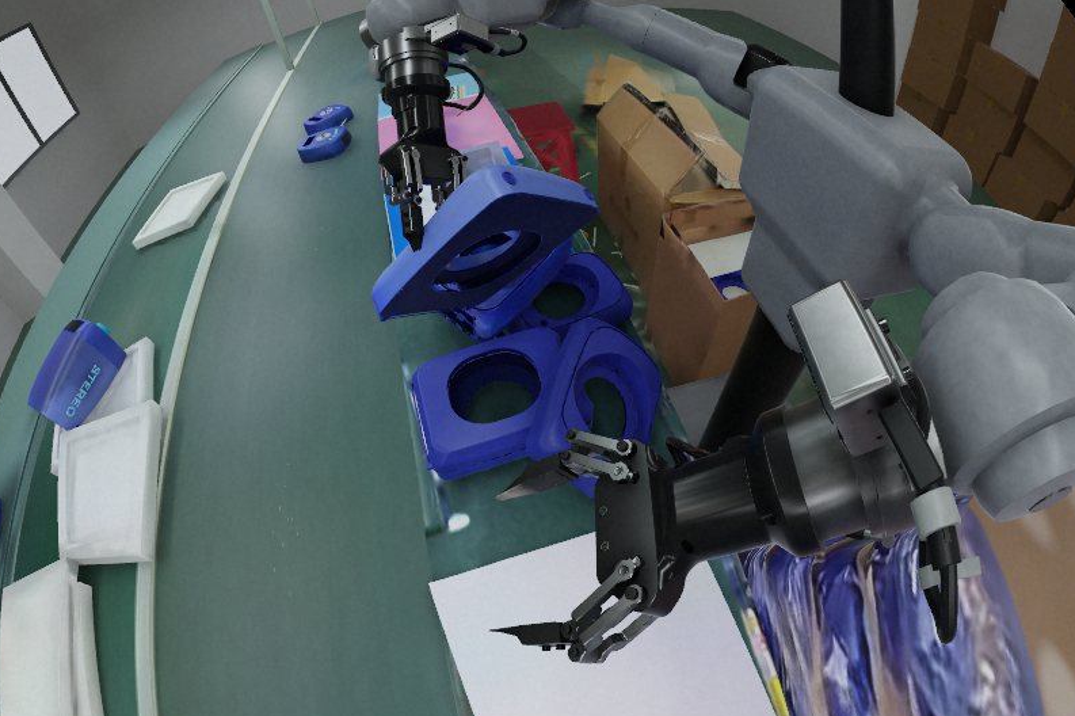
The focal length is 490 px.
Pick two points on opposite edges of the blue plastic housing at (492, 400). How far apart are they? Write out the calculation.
Physical size ≈ 17.6 cm
Endpoints: (475, 344), (511, 461)
Apparent size = √((511 − 475)² + (461 − 344)²) = 122 px
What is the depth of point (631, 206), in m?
1.65
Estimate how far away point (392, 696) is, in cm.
56.0
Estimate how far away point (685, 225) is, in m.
1.33
